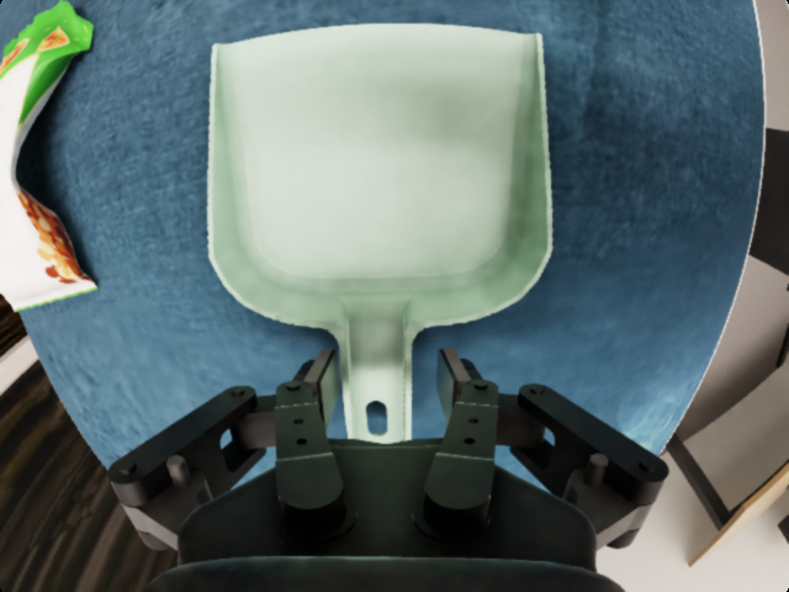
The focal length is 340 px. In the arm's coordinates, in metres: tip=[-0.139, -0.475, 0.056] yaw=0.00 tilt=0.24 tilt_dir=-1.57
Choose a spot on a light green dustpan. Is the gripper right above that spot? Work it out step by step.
Light green dustpan: at (358, 220)
Where the gripper would land: (387, 366)
Error right in the picture ≈ -0.013 m
Error up in the picture ≈ 0.063 m
Picture right, in the arm's axes = (cos(yaw), sin(yaw)) = (cos(0.00), sin(0.00)) = (1.000, 0.000)
Picture up, in the arm's axes = (-sin(yaw), cos(yaw)) = (0.000, 1.000)
Move = error right × picture right + error up × picture up = -0.013 × (1.000, 0.000) + 0.063 × (0.000, 1.000) = (-0.013, 0.063) m
Target = tip + move = (-0.139, -0.475) + (-0.013, 0.063) = (-0.152, -0.412) m
Length of the move = √((-0.013)² + 0.063²) = 0.064 m
Lined up (within 0.02 m)? 0.064 ≥ 0.02, so no
